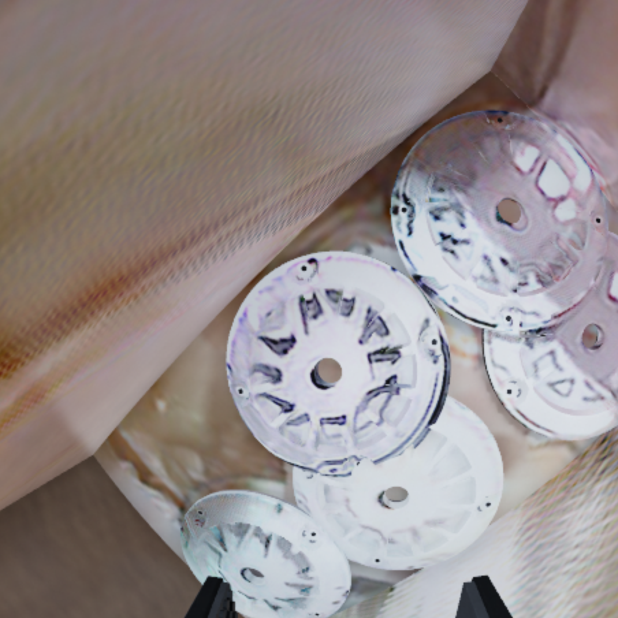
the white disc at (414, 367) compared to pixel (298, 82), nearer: pixel (298, 82)
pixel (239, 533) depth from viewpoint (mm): 245
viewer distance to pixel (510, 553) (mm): 191
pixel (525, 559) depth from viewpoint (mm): 176
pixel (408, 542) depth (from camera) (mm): 224
